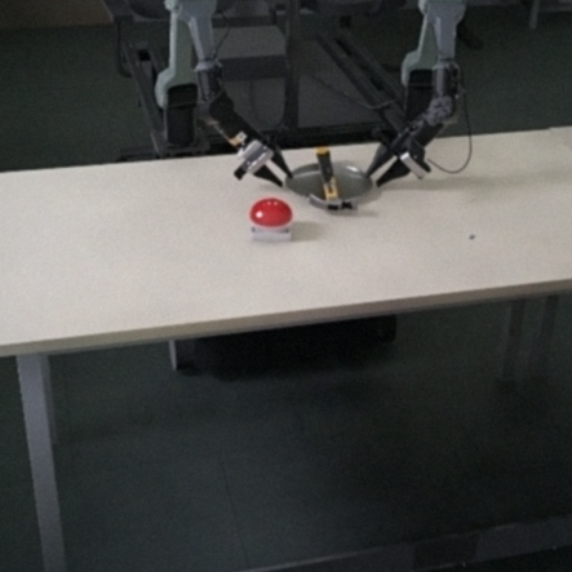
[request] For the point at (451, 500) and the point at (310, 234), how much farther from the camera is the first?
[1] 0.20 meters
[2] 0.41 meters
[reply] [2]
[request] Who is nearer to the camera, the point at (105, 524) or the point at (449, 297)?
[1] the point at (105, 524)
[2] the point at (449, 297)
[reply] [2]
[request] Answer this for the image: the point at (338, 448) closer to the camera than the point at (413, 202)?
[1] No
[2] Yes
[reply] [1]
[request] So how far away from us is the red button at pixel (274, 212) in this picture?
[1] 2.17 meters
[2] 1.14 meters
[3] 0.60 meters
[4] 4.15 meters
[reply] [1]
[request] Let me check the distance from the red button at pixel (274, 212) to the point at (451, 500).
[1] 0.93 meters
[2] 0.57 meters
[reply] [1]
